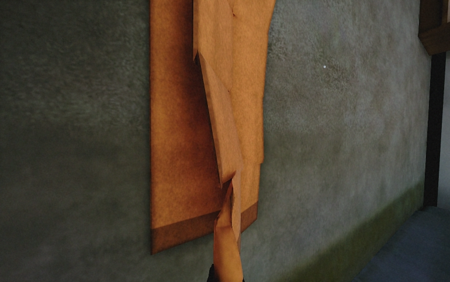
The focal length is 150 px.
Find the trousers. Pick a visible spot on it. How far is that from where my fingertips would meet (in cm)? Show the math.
Where the fingertips would meet: at (225, 260), depth ≈ 8.6 cm
Trousers: at (199, 87), depth ≈ 15.2 cm
Ahead = object depth - fingertip depth = 15.2 - 8.6 = 6.6 cm
Right of the fingertips ≈ -2.6 cm
Down from the fingertips ≈ -12.3 cm
Distance = sqrt(ahead^2 + right^2 + down^2) = sqrt(6.6^2 + (-2.6)^2 + (-12.3)^2) = 14.2 cm
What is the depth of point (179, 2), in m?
0.14
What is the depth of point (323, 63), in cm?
27.8
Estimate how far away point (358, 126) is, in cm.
37.2
